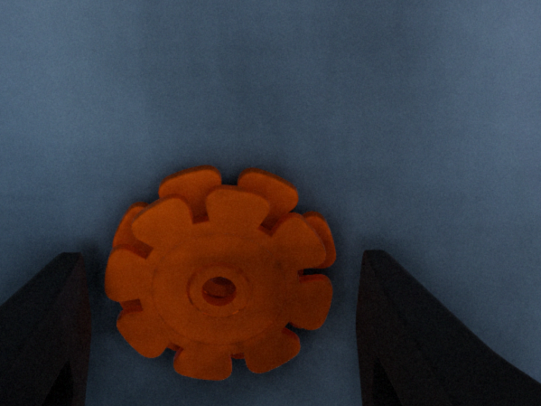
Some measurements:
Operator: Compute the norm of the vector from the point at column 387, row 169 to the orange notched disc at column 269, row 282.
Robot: I'd say 2.3 centimeters.
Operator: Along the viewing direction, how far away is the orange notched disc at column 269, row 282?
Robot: It's about 12.1 centimeters away.
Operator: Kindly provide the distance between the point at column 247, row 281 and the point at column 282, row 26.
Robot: Approximately 3.6 centimeters.
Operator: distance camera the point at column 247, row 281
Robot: I'd say 12.0 centimeters.
